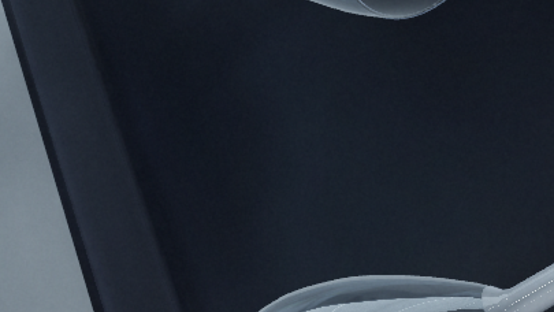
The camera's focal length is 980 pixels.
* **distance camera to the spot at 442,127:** 32.9 centimeters.
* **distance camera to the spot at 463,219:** 31.8 centimeters.
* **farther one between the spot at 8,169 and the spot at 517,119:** The spot at 8,169.
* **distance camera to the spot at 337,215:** 35.9 centimeters.
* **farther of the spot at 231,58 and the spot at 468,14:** The spot at 231,58.
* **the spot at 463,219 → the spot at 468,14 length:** 6.9 centimeters.
